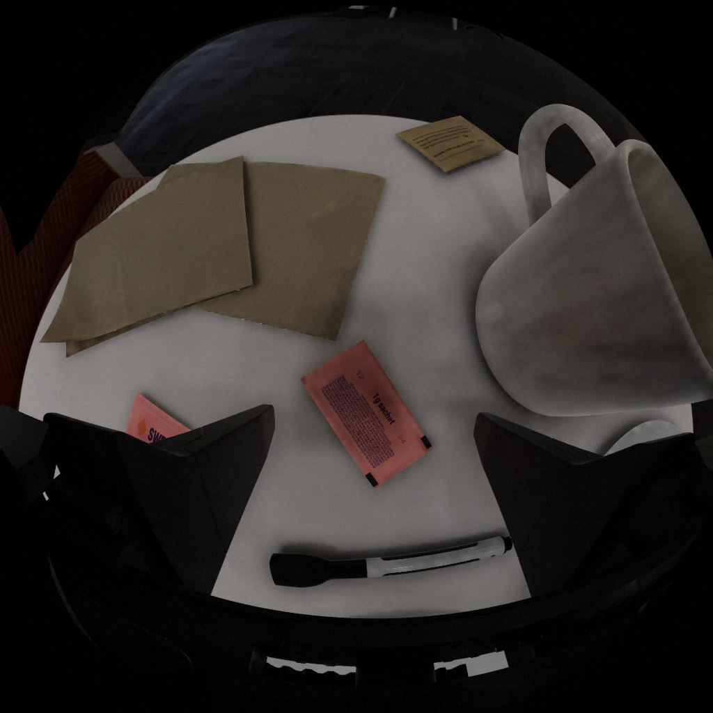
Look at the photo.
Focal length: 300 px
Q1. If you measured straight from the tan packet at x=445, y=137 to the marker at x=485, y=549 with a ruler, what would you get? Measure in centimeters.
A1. 25.1 centimeters

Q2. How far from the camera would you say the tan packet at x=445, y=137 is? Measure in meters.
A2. 0.161 meters

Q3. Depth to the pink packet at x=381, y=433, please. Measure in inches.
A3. 5.3 inches

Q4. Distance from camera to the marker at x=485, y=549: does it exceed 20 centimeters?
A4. No

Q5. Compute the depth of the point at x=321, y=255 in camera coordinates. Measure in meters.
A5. 0.150 meters

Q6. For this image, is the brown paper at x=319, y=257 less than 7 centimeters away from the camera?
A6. No

